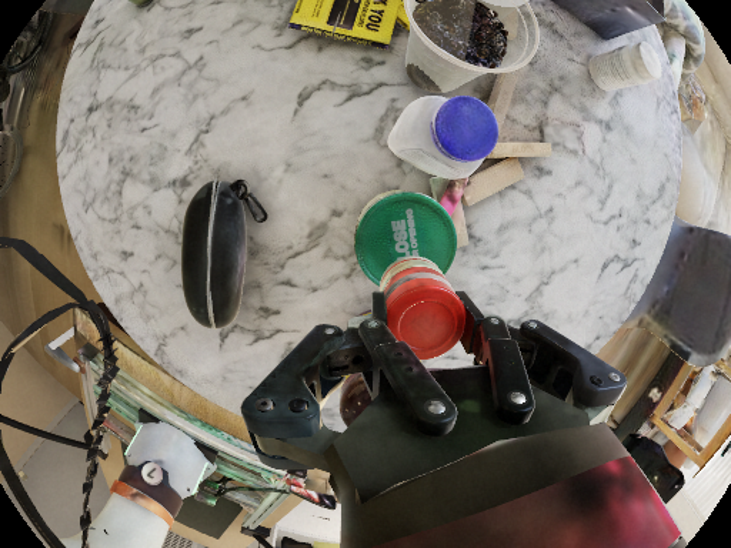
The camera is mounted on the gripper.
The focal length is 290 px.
Question: The small container at (426, 270) or the black oval case at (216, 257): which one is farther away from the camera? Reply in plain English.
Answer: Probably the black oval case.

Question: Report the depth value at the spot at (337, 217). Reply in plain English.
Answer: Roughly 29.4 cm from the viewpoint.

Question: 10 cm: is the spot at (583, 154) farther than that from the camera? Reply YES or NO.
Answer: YES

Question: For this image, determine the depth of the spot at (551, 314). Reply in plain English.
Answer: It's about 34.0 cm away.

